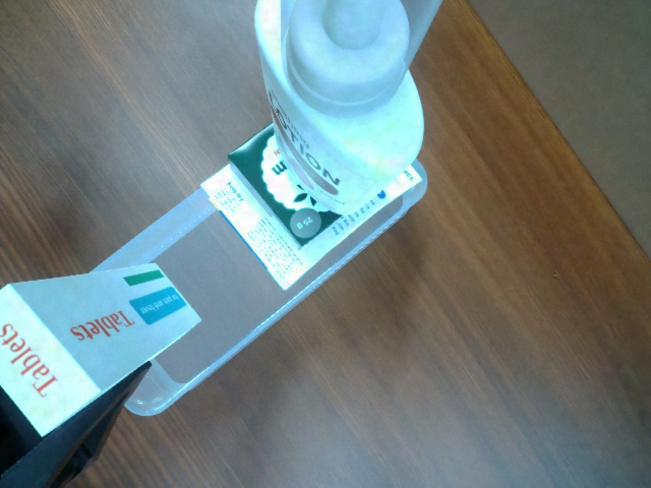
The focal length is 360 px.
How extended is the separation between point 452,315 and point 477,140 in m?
0.195

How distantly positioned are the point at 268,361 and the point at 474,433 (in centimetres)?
23.2

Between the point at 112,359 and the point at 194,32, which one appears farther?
the point at 194,32

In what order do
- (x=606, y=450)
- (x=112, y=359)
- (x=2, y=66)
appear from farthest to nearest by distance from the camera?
1. (x=606, y=450)
2. (x=2, y=66)
3. (x=112, y=359)

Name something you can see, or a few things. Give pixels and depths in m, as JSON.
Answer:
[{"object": "white box", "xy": [58, 370], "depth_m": 0.127}]

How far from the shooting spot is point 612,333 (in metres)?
0.400

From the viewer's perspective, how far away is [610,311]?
40.1 cm

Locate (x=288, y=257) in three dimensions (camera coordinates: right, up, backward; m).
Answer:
(-0.021, -0.008, -0.207)

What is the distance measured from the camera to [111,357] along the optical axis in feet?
0.476

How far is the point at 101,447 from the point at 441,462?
1.067ft

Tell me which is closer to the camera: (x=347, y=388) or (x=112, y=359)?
(x=112, y=359)

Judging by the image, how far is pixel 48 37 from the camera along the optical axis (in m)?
0.369

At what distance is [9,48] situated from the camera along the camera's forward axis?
0.365 m

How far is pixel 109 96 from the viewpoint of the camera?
37.0cm

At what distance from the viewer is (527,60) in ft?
1.278

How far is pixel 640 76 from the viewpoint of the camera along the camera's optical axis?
11.93 inches

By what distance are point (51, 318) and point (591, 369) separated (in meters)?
0.486

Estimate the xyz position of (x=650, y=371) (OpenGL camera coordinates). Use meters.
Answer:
(0.362, -0.142, -0.401)
